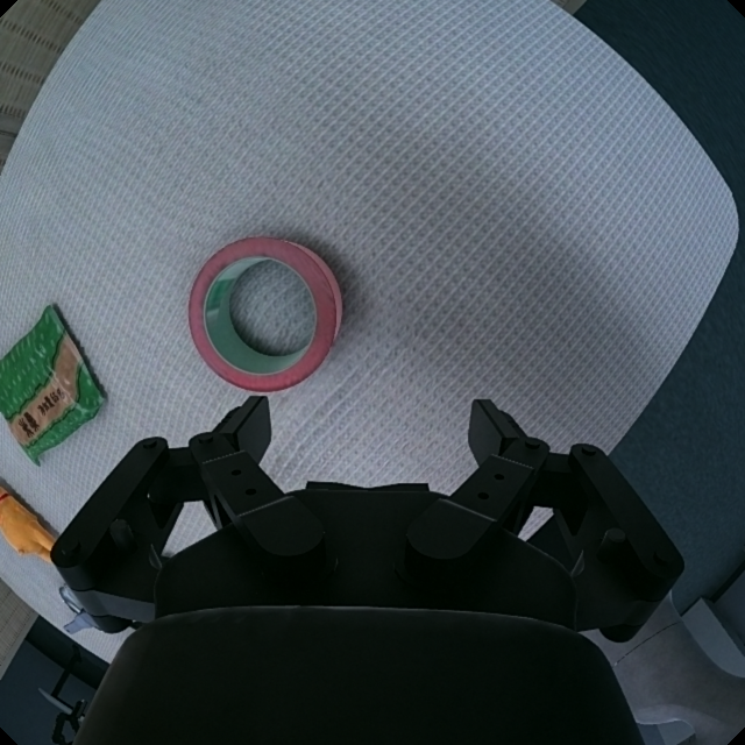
(1) Is the red tape roll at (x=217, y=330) sitting left or right of the fingertips?
Solution: left
(2) Lining up with the spot at (x=190, y=434) — what's the left/right and up/down move for the gripper? [centimetres] A rough figure will do.
Solution: left: 17, down: 8
(3) Is the separation between the spot at (x=112, y=269) and the tool tip below 10 cm?
Solution: No
(4) how much to move the arm left or right and up or down so it lines up with the spot at (x=610, y=94)
[centimetres] A rough figure will do.
Solution: right: 22, up: 25
(5) Is the red tape roll beyond where the jaws end up after a 6 cm advance along their pointing direction?
Solution: Yes
